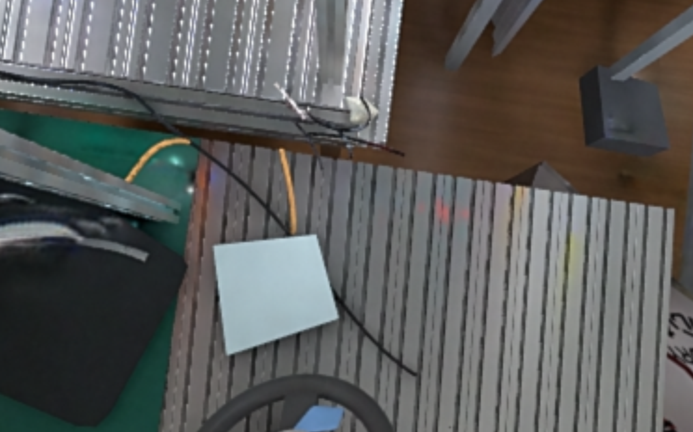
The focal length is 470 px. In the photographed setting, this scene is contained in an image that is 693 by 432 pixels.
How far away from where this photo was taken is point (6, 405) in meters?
0.63

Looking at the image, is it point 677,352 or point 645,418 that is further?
point 677,352

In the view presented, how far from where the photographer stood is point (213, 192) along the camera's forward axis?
0.69m

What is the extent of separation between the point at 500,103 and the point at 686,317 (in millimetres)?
769

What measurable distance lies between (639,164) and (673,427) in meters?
0.78

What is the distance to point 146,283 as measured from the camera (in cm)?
65.1

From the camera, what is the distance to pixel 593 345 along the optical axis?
2.226 ft

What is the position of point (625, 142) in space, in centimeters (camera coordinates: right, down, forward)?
(80.3, -20.5, 136.4)

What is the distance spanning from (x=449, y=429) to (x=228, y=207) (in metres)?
0.46

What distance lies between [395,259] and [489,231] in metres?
0.15

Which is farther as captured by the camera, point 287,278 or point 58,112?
point 58,112

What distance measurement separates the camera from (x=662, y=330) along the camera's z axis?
2.251 ft

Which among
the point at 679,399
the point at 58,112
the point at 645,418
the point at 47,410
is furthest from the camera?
the point at 58,112

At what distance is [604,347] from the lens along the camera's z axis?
0.68 metres

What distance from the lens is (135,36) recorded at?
0.67m

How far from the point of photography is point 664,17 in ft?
4.98

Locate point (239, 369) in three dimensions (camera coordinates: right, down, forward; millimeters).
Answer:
(-152, 220, 653)
